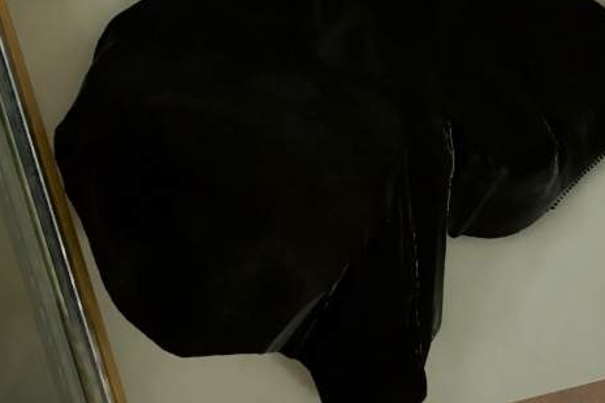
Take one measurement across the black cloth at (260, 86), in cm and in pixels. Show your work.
True span ~ 31.5 cm
Endpoints: (139, 0), (471, 236)
Apparent span = sqrt((471 - 139)**2 + (236 - 0)**2) = 407 px
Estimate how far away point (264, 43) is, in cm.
56.6
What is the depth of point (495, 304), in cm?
64.8
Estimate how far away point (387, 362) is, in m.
0.558
